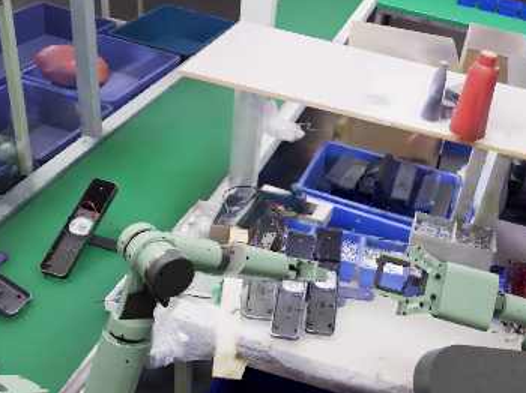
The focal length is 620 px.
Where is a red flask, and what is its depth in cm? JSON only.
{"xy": [472, 98], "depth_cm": 106.2}
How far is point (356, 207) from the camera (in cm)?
220.3
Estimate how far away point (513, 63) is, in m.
2.184
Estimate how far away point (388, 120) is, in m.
1.114
